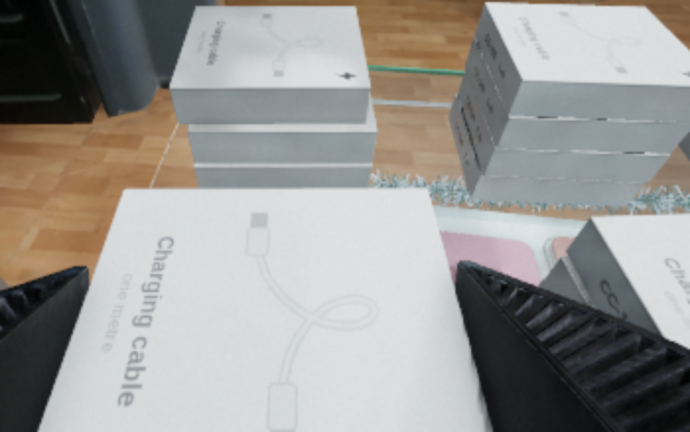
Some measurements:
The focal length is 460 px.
<question>Which is farther from the spot the photo was taken from, the spot at [440, 429] or the white cable box at [263, 139]? Format: JSON</question>
<answer>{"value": "white cable box at [263, 139]"}</answer>
<question>What is the distance between the camera and the spot at [620, 72] in millimeters? Format: JSON</question>
<answer>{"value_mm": 196}</answer>
<question>Identify whichever of the spot at [685, 154] and the spot at [209, 292] lies farther from the camera. Format: JSON</question>
<answer>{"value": "spot at [685, 154]"}</answer>
<question>Tell me by how much the spot at [38, 162] is farther from the camera than the spot at [121, 387]. In millimeters, please. Format: JSON</question>
<answer>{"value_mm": 1410}</answer>
<question>Work out how far the white cable box at [263, 139] is from the spot at [121, 387]. In millimeters, please. Format: JSON</question>
<answer>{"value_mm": 121}</answer>
<question>What's the camera's distance to the spot at [109, 46] in millimeters? Format: JSON</question>
<answer>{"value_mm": 1455}</answer>
